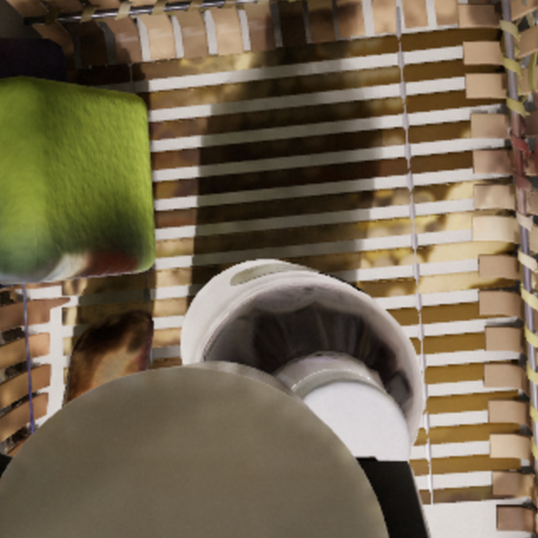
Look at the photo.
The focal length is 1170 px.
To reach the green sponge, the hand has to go left.
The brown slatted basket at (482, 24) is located 35.4 cm from the end effector's fingertips.
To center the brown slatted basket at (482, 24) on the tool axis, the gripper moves 11.4 cm right and 3.3 cm down.
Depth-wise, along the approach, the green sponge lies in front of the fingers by 23.1 cm.
